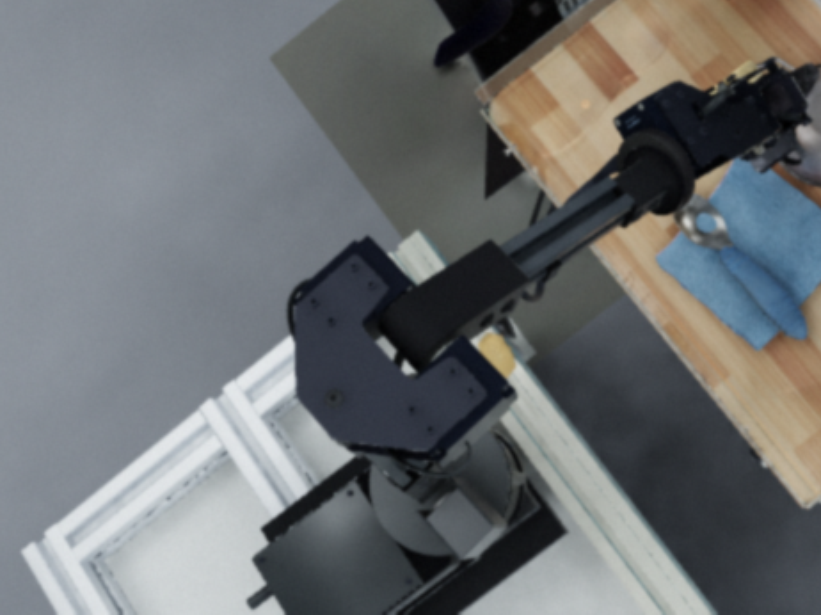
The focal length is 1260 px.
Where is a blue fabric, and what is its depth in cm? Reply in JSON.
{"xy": [745, 201], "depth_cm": 92.2}
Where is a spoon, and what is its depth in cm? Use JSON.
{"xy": [779, 303], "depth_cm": 88.9}
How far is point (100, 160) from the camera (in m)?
1.645
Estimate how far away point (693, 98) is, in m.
0.677
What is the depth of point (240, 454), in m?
0.993
